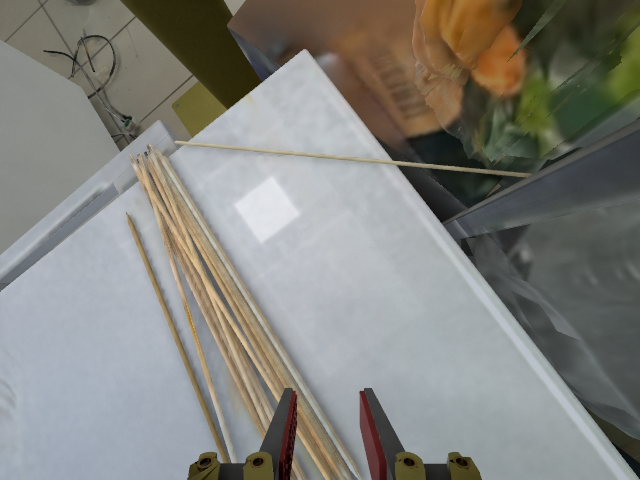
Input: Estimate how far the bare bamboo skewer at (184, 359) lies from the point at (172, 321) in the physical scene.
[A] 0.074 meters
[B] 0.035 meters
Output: [B]
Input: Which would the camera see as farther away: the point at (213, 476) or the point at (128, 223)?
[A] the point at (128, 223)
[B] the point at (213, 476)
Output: [A]
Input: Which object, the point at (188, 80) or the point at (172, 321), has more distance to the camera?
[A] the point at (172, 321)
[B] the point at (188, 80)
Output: [B]
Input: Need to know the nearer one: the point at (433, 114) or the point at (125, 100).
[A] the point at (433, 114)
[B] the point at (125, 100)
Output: [A]
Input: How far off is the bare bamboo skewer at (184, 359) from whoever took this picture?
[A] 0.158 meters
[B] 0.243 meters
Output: [B]
